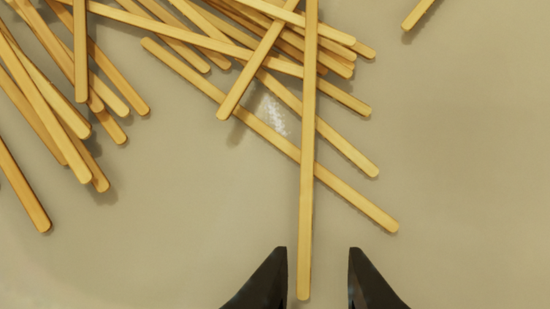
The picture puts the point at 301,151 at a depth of 14.4 cm.
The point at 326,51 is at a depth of 16.1 cm.
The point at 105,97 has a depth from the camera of 16.4 cm.
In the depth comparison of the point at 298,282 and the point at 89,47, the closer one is the point at 298,282.
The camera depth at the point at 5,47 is 16.8 cm.
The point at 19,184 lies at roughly 15.7 cm from the camera.
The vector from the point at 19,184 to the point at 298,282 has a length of 11.1 cm.
